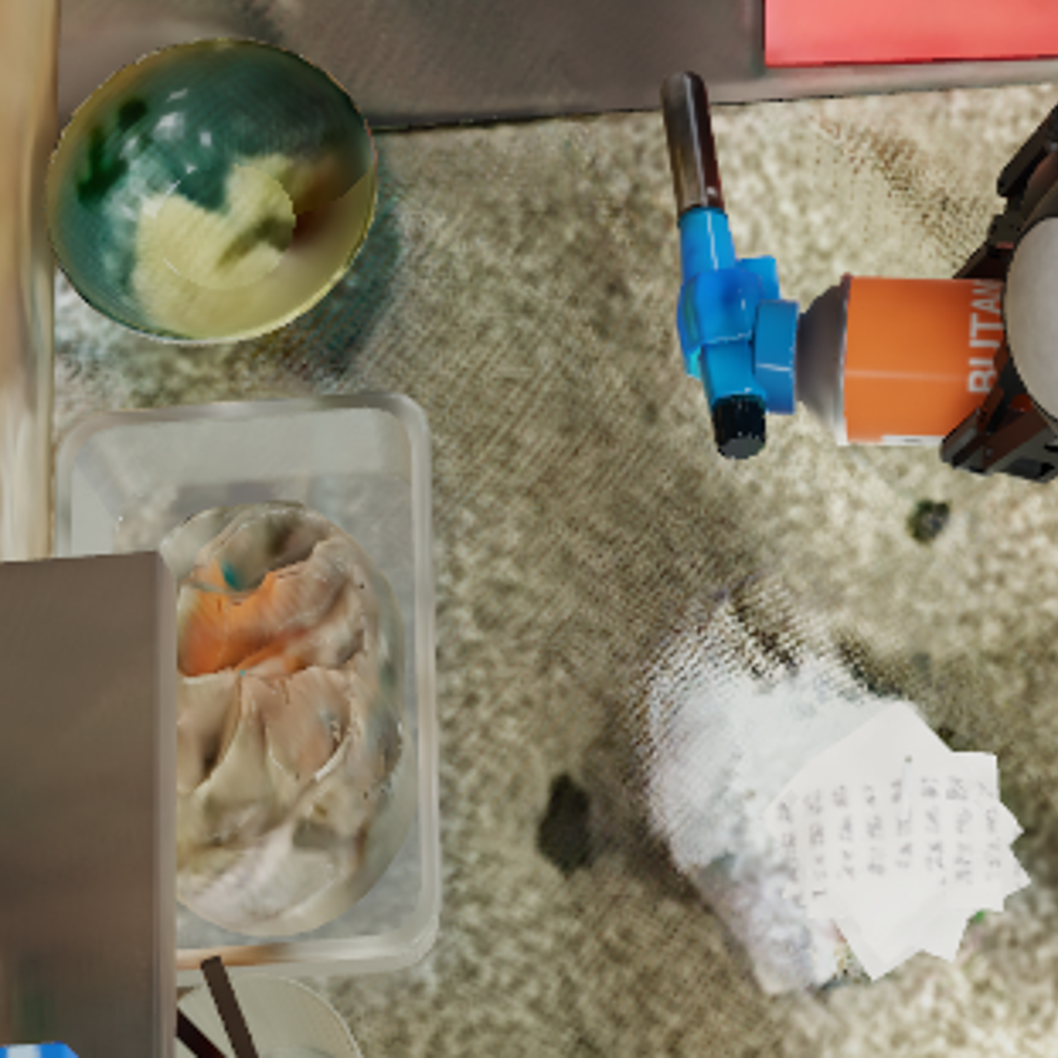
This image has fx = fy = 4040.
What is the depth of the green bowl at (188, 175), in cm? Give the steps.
Real span ≈ 14.0 cm
Opposite edges: (44, 192), (376, 192)
Span in the image = 376 - 44 = 332 px
Depth = focal length · real span / span in the image = 4040 · 14.0 / 332 = 170.4 cm
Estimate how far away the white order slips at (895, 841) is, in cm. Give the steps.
Real span ≈ 8.8 cm
Opposite edges: (820, 918), (982, 755)
Span in the image = √((982 - 820)² + (918 - 755)²) = 230 px
Depth = focal length · real span / span in the image = 4040 · 8.8 / 230 = 154.6 cm
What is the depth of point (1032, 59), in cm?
175.3
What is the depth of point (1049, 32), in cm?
175.4
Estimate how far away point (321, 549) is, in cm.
162.7
